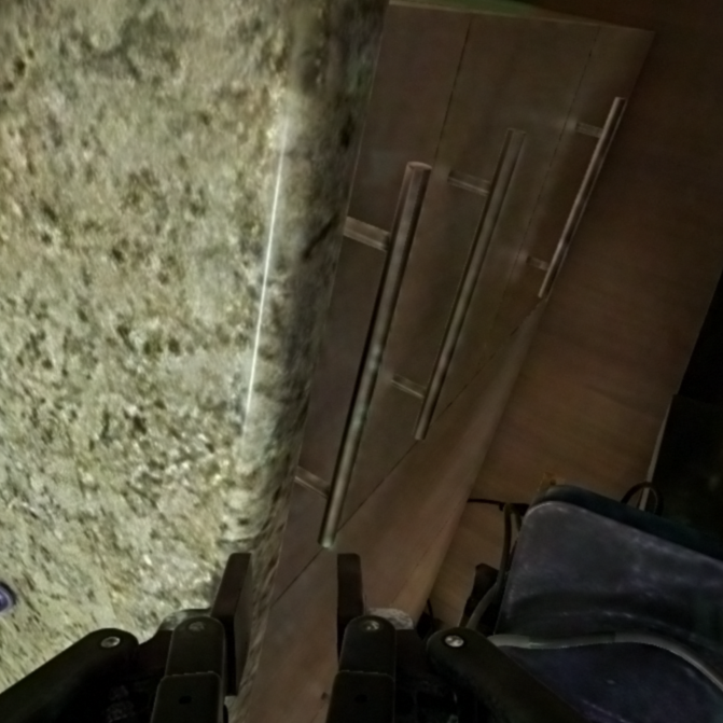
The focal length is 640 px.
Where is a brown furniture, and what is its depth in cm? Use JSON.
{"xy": [625, 46], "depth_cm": 64.5}
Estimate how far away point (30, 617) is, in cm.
38.5
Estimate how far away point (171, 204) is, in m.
0.196
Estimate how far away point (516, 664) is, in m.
0.134
